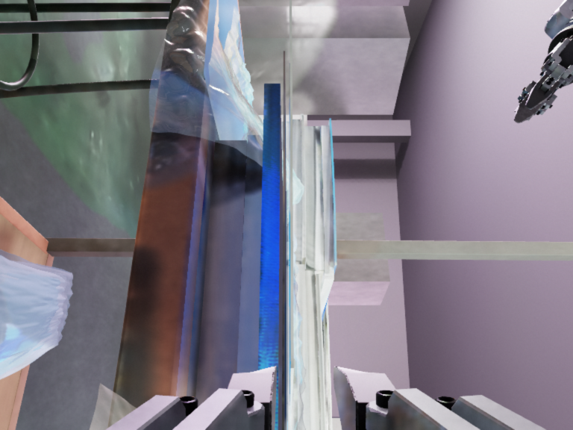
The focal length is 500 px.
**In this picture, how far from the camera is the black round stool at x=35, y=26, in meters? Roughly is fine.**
0.95

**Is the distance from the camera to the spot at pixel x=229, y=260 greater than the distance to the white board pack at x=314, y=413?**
No.

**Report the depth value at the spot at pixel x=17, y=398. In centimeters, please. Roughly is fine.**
126

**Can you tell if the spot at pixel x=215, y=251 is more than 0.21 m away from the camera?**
Yes.

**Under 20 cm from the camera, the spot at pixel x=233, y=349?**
No.

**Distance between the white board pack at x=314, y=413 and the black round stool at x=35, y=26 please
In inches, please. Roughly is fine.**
34

